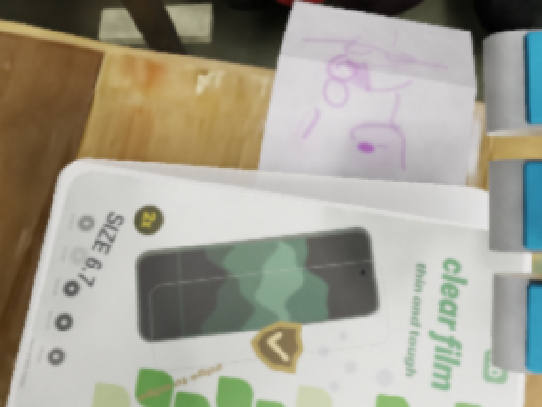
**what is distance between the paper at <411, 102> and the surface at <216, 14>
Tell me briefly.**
Roughly 0.901 metres.

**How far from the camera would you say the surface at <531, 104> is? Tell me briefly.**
The camera is 0.112 metres from the surface at <531, 104>.

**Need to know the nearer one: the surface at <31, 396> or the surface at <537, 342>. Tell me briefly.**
The surface at <537, 342>, it seems.

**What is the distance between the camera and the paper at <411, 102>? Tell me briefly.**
0.196 metres or so.

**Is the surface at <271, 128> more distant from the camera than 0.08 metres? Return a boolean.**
true

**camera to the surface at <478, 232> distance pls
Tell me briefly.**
That's 0.175 metres.

